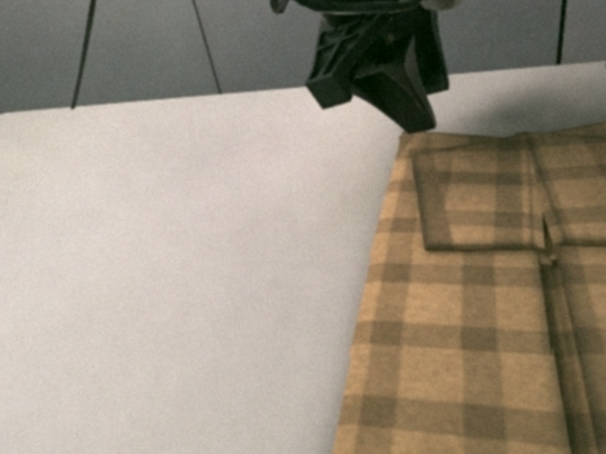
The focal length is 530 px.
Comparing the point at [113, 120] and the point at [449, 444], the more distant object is the point at [113, 120].
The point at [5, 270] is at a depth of 356 millimetres.
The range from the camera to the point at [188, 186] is 402 millimetres.
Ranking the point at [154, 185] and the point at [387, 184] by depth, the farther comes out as the point at [154, 185].
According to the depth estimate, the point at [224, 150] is 439 millimetres from the camera.
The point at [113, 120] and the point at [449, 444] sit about 463 millimetres from each other.
